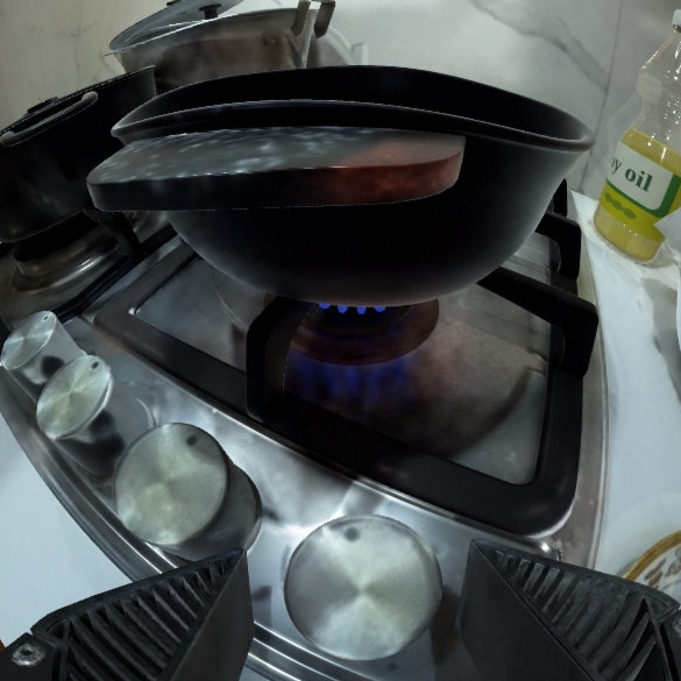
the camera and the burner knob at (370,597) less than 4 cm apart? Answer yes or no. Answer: no
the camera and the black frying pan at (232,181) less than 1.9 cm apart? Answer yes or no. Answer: no
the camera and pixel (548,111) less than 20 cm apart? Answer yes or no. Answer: yes
